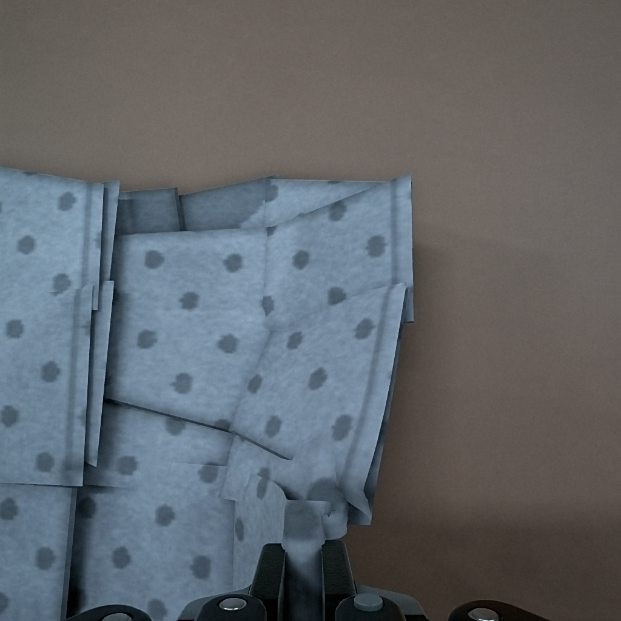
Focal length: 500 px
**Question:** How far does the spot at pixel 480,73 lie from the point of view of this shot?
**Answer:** 0.255 metres

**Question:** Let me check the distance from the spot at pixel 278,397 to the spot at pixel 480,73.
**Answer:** 0.192 metres

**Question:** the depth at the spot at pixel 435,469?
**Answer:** 0.223 metres

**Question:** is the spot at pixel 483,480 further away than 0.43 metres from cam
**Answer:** No

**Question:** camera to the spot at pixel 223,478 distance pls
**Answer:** 0.205 metres

